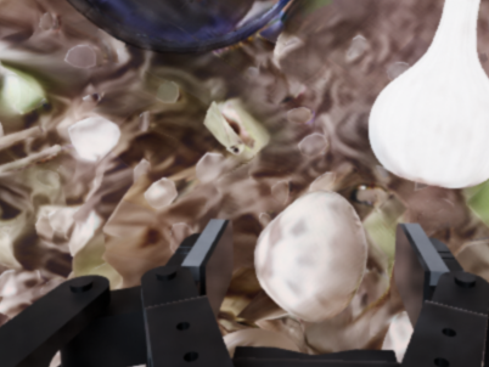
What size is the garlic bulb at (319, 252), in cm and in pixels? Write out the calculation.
Actual size ≈ 3.9 cm
Edge pixels: (273, 299), (357, 215)
Apparent size = √((357 − 273)² + (299 − 215)²) = 119 px
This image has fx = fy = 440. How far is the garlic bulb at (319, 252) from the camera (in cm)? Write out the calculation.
Depth = focal length × actual size / apparent size = 440 × 3.9 / 119 = 14.4 cm
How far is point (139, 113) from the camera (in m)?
0.171
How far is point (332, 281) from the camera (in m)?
0.139
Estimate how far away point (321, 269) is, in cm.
13.8
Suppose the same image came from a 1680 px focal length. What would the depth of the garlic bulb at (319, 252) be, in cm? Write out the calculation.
Depth = focal length × actual size / apparent size = 1680 × 3.9 / 119 = 55.1 cm
